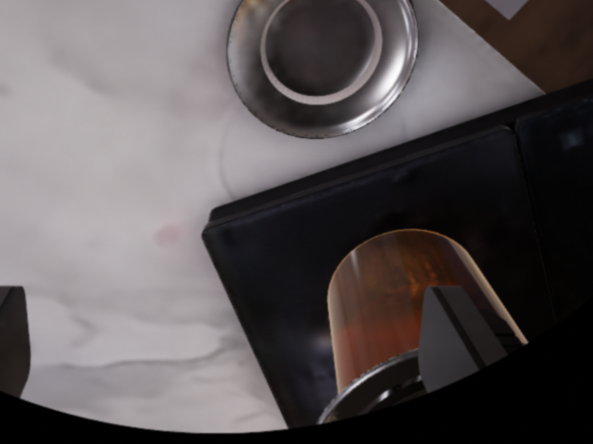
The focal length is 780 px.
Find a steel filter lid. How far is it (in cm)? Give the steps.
Position in the image: (312, 67)
Opposite edges: (226, 56), (416, 56)
Apparent size = 416 - 226 = 190 px
Physical size ≈ 7.2 cm
Distance from the camera = focal length · physical size / apparent size = 780 · 7.2 / 190 = 29.6 cm
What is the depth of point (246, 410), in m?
0.392
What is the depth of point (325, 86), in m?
0.311
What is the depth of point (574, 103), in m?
0.293
